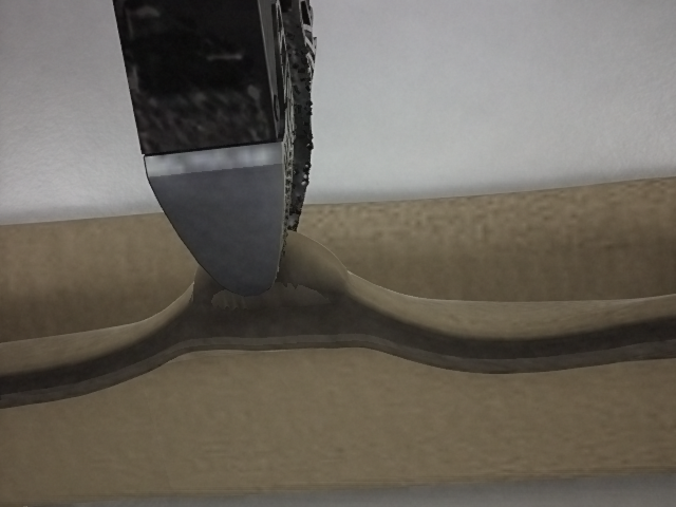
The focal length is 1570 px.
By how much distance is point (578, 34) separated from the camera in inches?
18.76

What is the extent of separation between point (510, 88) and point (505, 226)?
0.186ft

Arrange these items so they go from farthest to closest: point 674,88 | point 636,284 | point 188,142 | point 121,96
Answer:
point 121,96, point 674,88, point 636,284, point 188,142

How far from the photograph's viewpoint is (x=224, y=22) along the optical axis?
0.949 ft

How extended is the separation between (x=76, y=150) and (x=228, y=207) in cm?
18.9

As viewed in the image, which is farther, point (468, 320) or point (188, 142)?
point (468, 320)

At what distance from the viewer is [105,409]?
1.317 feet

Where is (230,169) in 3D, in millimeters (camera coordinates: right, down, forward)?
(-20, -16, 300)

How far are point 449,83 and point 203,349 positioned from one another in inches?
6.34

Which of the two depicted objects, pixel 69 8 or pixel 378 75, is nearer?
pixel 378 75

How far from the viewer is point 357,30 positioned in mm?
491

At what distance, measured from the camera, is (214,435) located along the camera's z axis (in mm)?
404

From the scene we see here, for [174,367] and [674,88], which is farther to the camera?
[674,88]

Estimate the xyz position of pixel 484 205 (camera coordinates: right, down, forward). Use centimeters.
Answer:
(4.1, -1.3, 43.8)

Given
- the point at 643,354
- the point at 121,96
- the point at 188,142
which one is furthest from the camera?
the point at 121,96

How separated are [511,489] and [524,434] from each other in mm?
27

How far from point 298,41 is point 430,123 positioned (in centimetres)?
14.1

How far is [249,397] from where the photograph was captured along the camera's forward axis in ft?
1.302

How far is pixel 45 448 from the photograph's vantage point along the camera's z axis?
411 mm

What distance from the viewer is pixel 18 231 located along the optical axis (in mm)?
454

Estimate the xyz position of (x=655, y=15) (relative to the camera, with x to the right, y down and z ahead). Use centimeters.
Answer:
(9.6, -7.2, 47.5)

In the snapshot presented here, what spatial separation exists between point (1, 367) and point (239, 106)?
11.3 centimetres

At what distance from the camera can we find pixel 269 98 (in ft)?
0.965
